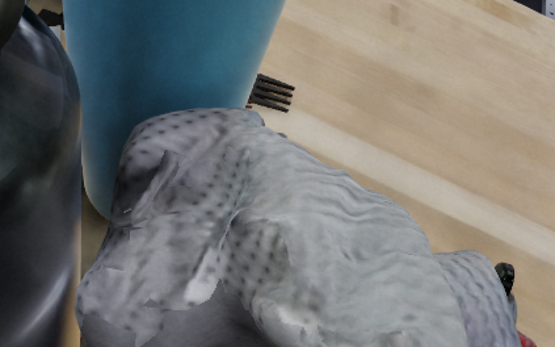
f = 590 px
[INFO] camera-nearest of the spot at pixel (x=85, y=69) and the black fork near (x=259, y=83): The spot at pixel (x=85, y=69).
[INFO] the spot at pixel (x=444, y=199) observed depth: 0.365 m.
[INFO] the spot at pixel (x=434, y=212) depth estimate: 0.357 m.
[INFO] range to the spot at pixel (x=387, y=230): 0.172 m.
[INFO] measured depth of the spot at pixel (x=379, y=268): 0.156 m.
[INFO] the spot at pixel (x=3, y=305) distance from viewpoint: 0.145 m.
